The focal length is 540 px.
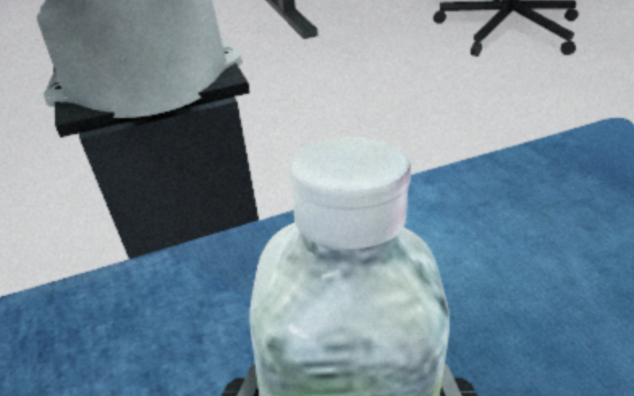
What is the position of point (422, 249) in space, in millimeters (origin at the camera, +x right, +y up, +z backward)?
(32, -16, -162)

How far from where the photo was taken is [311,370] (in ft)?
0.452

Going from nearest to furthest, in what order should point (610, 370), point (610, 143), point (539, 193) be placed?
1. point (610, 370)
2. point (539, 193)
3. point (610, 143)

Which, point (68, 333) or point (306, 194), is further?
point (68, 333)

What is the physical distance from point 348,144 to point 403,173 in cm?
2.2

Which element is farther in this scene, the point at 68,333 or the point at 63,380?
the point at 68,333

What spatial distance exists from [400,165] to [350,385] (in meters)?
0.058

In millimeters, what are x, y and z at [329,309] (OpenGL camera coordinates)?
(3, -28, -137)

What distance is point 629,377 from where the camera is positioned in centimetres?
26.4

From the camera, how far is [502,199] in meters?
0.372

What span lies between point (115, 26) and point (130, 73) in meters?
0.040

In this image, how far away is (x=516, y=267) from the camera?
0.324m

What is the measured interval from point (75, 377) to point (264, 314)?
7.71 inches

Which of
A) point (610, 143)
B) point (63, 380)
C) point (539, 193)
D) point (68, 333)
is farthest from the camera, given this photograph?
point (610, 143)

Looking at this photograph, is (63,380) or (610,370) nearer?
(610,370)

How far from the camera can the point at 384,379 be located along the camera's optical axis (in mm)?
137

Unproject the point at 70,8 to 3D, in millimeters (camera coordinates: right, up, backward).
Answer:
(-199, 154, -442)

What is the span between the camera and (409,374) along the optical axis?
137mm

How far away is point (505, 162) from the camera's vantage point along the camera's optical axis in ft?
1.328

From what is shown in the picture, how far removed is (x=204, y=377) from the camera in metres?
0.284

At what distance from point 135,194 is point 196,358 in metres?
0.273

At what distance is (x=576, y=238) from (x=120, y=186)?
15.60 inches

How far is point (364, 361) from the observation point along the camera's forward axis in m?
0.134
